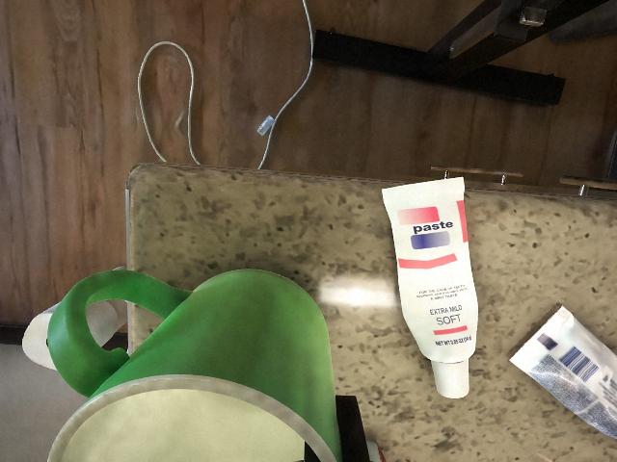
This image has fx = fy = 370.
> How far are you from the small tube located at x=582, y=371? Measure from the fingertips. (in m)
around 0.139 metres
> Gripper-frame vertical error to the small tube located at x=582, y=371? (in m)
down by 0.018 metres
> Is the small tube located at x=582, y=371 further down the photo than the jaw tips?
no
